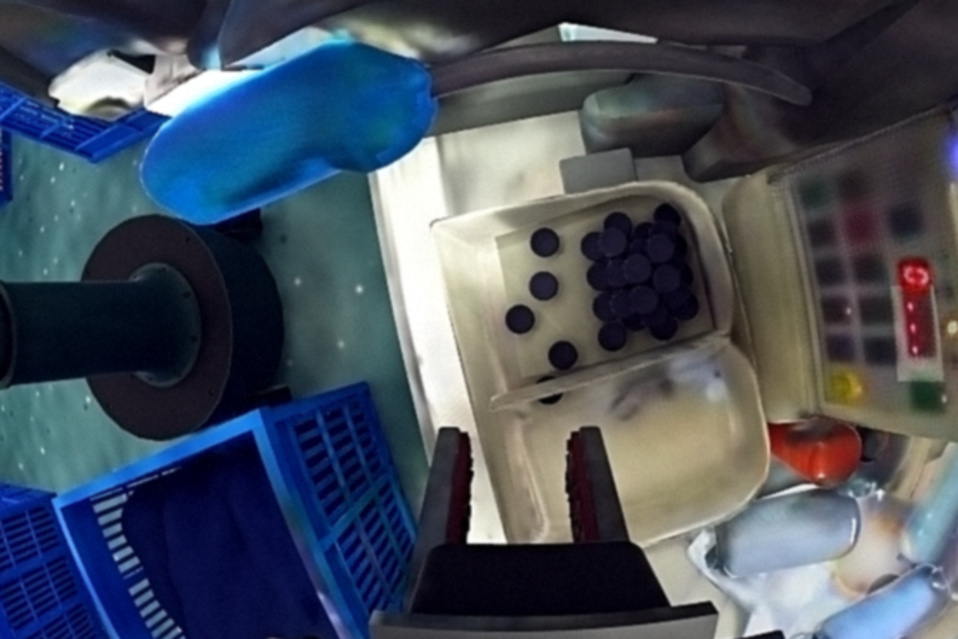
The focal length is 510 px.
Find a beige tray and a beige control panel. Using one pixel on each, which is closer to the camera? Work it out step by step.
Beige tray: pixel (705, 423), depth ≈ 25.3 cm
Beige control panel: pixel (869, 249), depth ≈ 14.9 cm
Comparison: 14.9 < 25.3
Closer: beige control panel
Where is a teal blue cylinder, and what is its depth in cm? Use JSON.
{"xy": [916, 542], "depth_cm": 28.7}
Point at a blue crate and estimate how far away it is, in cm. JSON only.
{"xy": [313, 574], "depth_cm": 61.0}
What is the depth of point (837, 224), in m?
0.161
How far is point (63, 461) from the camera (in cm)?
116.6
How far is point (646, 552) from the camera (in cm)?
33.3
